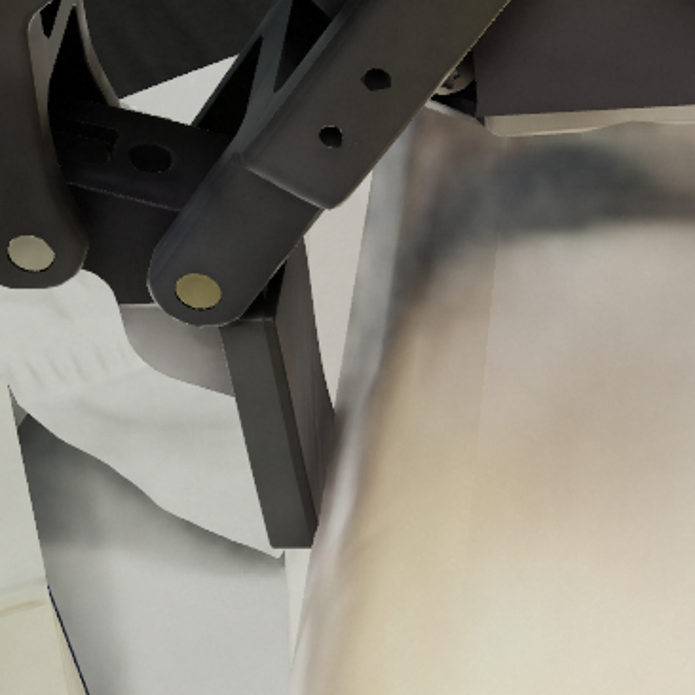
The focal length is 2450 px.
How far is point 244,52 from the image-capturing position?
0.280 metres

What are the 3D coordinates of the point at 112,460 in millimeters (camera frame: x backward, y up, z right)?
(-579, -27, -55)

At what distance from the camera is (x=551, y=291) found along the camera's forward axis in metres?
0.284

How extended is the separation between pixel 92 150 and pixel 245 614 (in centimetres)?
30.8

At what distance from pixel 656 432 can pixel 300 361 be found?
0.049 meters

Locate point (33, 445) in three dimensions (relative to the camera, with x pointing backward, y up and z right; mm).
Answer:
(-632, -25, -81)

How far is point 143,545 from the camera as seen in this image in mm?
598

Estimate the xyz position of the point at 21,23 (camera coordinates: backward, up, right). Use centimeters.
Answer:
(-25.1, 3.3, -3.3)

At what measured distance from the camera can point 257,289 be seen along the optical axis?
0.272 m

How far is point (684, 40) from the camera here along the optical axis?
24.6 centimetres

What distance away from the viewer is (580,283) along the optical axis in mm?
283

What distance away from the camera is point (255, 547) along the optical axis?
577mm

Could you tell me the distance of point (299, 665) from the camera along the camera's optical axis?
278mm

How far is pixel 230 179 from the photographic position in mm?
261
